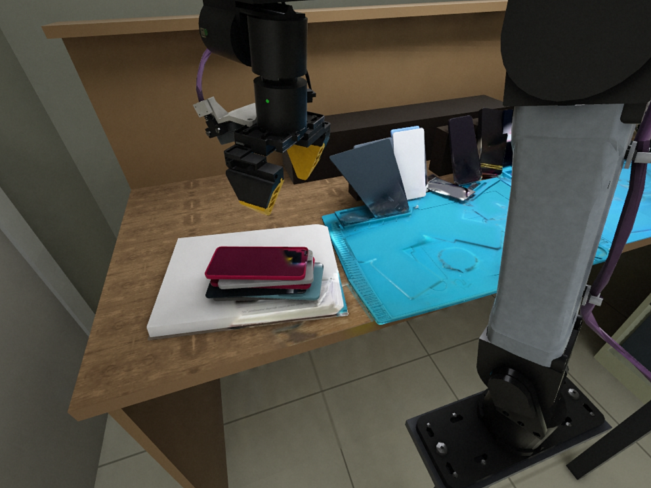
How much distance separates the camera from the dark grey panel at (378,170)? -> 66.8cm.
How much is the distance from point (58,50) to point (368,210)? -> 142.3cm.
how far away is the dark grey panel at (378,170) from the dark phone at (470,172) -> 25.1cm.
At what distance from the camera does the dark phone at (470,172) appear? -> 76.2cm.
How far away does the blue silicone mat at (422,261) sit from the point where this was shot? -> 57.3cm.
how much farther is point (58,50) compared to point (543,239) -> 103.5cm.
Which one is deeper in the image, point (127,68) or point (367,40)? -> Point (367,40).
